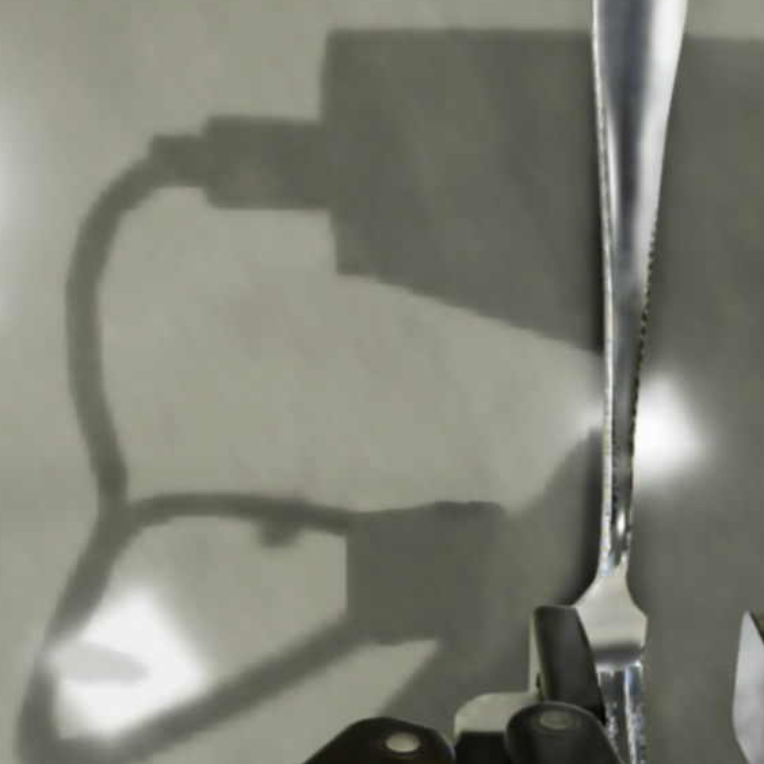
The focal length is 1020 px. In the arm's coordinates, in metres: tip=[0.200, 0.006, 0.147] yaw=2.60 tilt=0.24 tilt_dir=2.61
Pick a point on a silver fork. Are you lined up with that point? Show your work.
Silver fork: at (623, 2)
Spot straight below the gripper: (536, 537)
Gap right in the picture ≈ 0.011 m
Gap up in the picture ≈ 0.112 m
Picture right, in the arm's axes = (cos(yaw), sin(yaw)) = (cos(2.60), sin(2.60)) = (-0.857, 0.516)
Picture up, in the arm's axes = (-sin(yaw), cos(yaw)) = (-0.516, -0.857)
Move = gap right * picture right + gap up * picture up = 0.011 * (-0.857, 0.516) + 0.112 * (-0.516, -0.857) = (-0.067, -0.090) m
Goal = tip + move = (0.200, 0.006) + (-0.067, -0.090) = (0.133, -0.084) m
Length of the move = sqrt((-0.067)^2 + (-0.090)^2) = 0.112 m
Lined up (within 0.02 m)? 0.112 >= 0.02, so no
